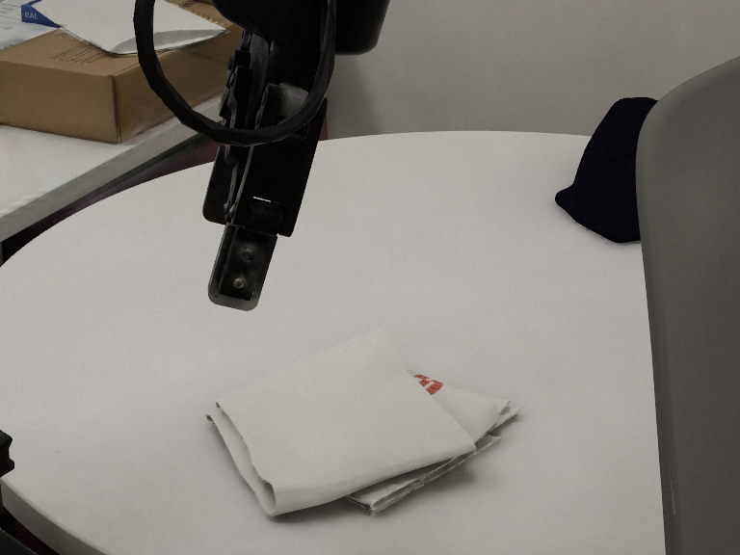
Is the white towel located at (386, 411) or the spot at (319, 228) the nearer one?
the white towel located at (386, 411)
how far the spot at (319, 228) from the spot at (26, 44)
0.52 m
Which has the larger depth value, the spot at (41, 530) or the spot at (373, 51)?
the spot at (373, 51)
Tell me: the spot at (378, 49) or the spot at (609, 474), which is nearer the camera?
the spot at (609, 474)
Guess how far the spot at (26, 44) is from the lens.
1.72 m
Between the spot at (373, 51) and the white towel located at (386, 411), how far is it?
1.06 m
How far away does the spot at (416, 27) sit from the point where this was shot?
1.97 m
